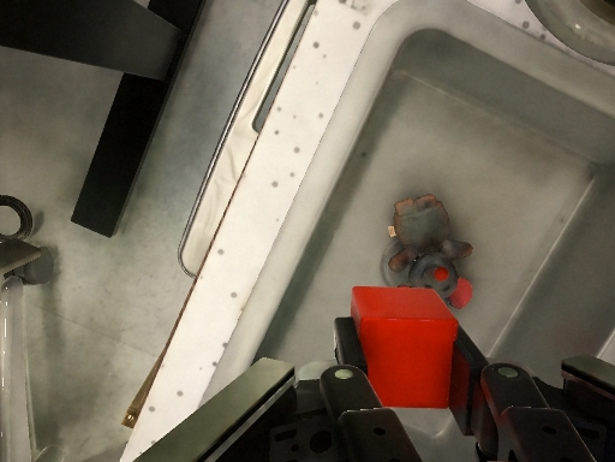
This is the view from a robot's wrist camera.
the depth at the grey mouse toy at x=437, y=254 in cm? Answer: 29.5 cm
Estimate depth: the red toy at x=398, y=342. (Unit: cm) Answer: 14.6 cm
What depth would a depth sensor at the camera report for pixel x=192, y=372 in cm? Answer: 25.0 cm
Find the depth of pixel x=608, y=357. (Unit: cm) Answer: 24.8 cm
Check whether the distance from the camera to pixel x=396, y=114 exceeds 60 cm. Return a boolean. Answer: False
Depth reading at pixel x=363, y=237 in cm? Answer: 30.6 cm
